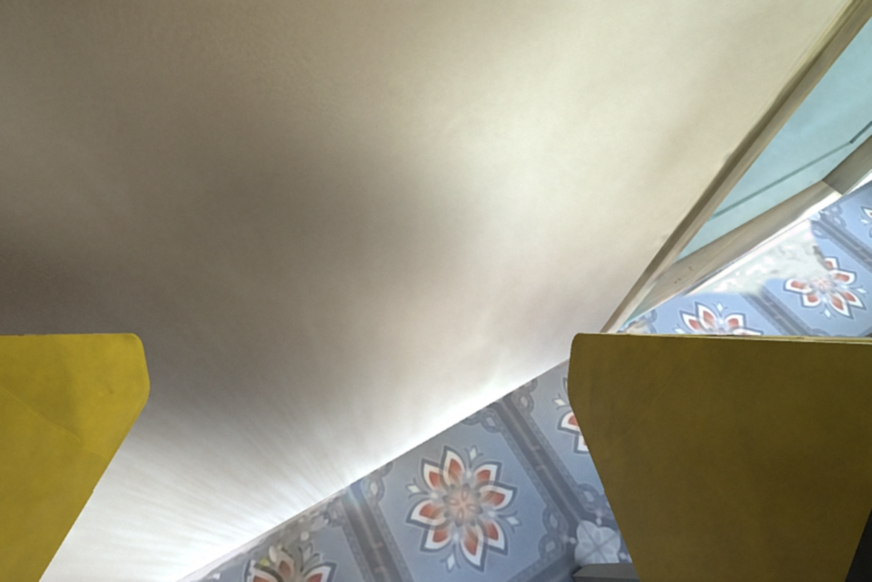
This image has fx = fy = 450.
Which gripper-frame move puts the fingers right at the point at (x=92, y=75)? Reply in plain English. Roughly 124 mm left, 73 mm up and 126 mm forward.
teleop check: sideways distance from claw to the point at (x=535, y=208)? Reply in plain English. Approximately 150 mm right.
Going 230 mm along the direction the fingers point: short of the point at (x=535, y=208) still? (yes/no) Yes
